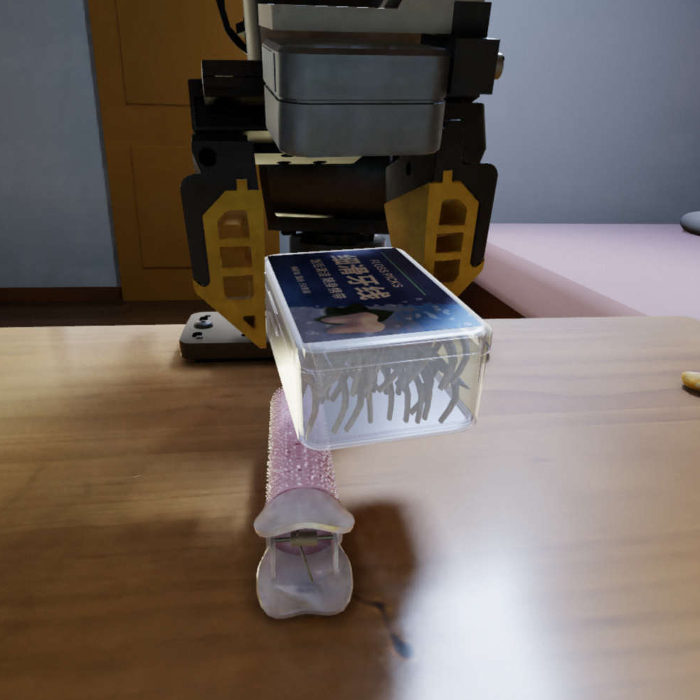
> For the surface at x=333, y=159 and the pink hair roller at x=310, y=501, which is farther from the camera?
surface at x=333, y=159
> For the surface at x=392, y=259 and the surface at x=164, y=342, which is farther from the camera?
surface at x=164, y=342
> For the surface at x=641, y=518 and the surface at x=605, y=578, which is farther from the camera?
surface at x=641, y=518
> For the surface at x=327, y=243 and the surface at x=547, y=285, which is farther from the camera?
surface at x=547, y=285
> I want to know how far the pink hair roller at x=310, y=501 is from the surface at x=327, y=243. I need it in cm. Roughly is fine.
21
